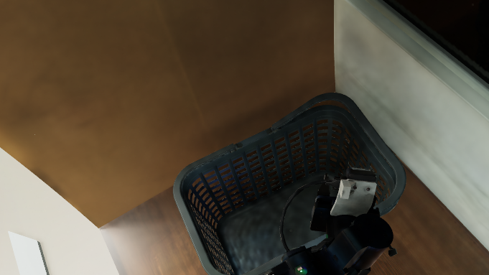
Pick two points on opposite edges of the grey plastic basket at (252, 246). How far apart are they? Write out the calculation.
True size ≈ 43.3 cm
Edges: (192, 241), (381, 137)
Apparent size = sqrt((381 - 192)^2 + (241 - 137)^2) = 216 px
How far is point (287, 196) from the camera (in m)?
1.201
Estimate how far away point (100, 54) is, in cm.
88.1
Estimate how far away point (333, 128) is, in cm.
129.6
